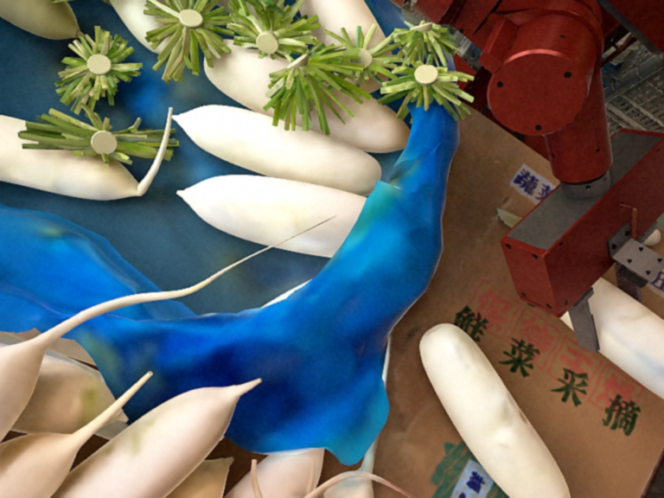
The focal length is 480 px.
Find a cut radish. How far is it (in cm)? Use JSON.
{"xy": [98, 72], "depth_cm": 48.2}
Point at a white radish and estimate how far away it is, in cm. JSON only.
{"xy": [509, 456], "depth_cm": 44.9}
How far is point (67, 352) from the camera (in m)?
0.419
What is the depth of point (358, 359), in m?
0.452
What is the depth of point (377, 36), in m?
0.496
